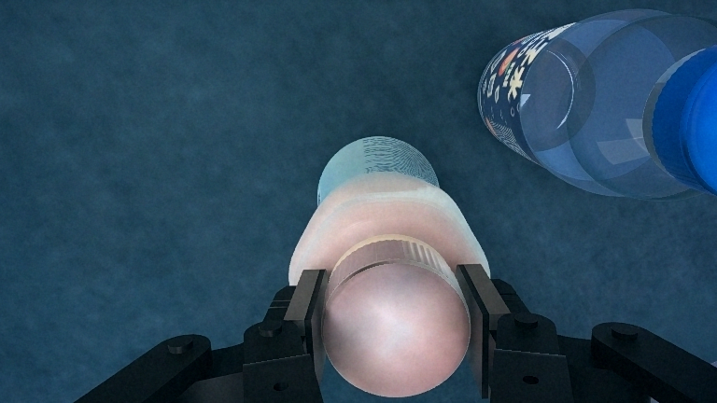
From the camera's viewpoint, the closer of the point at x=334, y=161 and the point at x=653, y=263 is the point at x=334, y=161.
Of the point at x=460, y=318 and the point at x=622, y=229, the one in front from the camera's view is the point at x=460, y=318.
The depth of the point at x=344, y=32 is 31.9 cm.
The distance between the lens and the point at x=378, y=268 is 13.2 cm.
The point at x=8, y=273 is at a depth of 36.4 cm.
